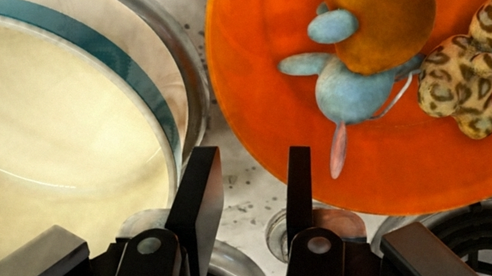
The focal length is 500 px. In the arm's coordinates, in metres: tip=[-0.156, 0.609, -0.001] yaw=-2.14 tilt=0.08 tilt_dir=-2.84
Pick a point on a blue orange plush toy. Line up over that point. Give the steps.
Blue orange plush toy: pixel (385, 31)
Spot straight below the gripper: (261, 52)
Error right in the image ~ 0.045 m
Error up in the image ~ 0.025 m
Image right, in the arm's axes = (cos(yaw), sin(yaw)) = (cos(-2.14), sin(-2.14)) = (-0.539, -0.842)
Image up, in the arm's axes = (-sin(yaw), cos(yaw)) = (0.842, -0.539)
Move = error right * image right + error up * image up = 0.045 * (-0.539, -0.842) + 0.025 * (0.842, -0.539) = (-0.003, -0.051) m
Target = tip + move = (-0.156, 0.609) + (-0.003, -0.051) = (-0.159, 0.558) m
Distance to move = sqrt((-0.003)**2 + (-0.051)**2) = 0.051 m
Lined up before moving (within 0.02 m)? 0.051 >= 0.02, so no
